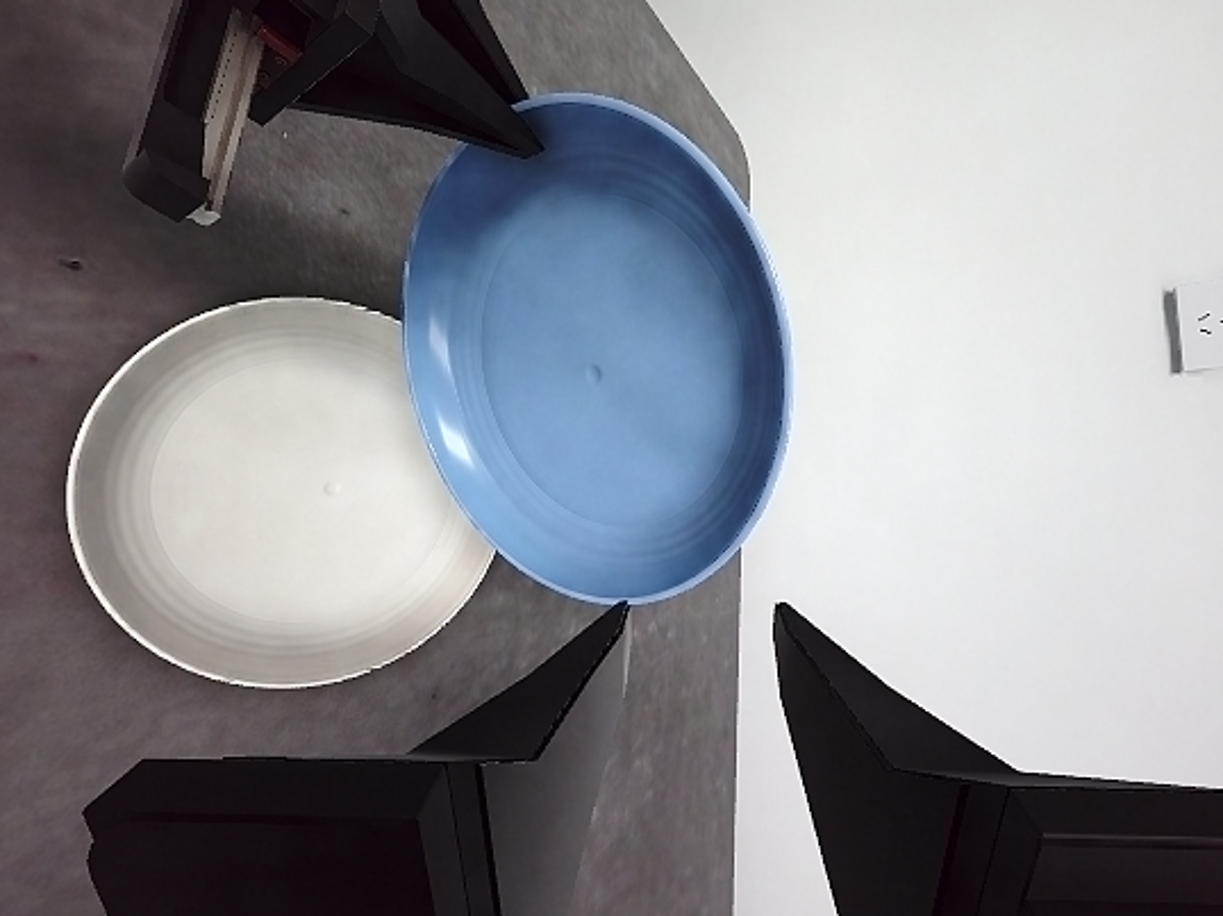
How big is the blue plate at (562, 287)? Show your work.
Actual span ≈ 19.5 cm
Edges: (597, 96), (597, 601)
Apparent span = 601 − 96 = 505 px
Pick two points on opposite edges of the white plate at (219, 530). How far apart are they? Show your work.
Actual span ≈ 18.5 cm
Edges: (189, 320), (338, 681)
Apparent span = √((338 − 189)² + (681 − 320)²) = 391 px
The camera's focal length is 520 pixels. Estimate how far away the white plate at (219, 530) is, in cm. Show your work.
Depth = focal length × actual span / apparent span = 520 × 18.5 / 391 = 24.6 cm
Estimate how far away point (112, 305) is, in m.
0.224
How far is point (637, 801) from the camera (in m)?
0.504
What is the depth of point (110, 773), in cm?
21.8
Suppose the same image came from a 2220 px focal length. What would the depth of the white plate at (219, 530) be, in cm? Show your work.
Depth = focal length × actual span / apparent span = 2220 × 18.5 / 391 = 105.0 cm
